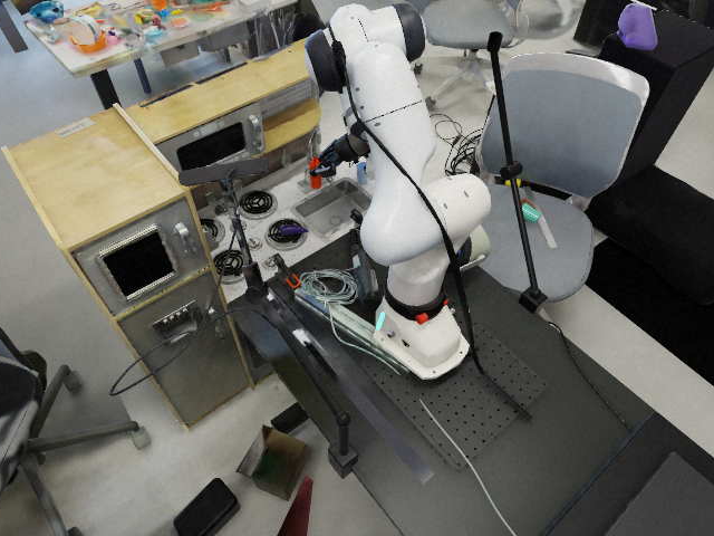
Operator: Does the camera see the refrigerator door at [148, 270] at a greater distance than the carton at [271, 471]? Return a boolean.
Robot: False
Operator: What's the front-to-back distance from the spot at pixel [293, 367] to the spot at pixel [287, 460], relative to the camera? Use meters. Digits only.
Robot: 0.42
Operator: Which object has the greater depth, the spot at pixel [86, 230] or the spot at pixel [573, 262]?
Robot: spot at pixel [573, 262]
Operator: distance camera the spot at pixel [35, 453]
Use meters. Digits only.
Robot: 1.56
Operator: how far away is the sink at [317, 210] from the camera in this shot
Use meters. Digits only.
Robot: 1.75
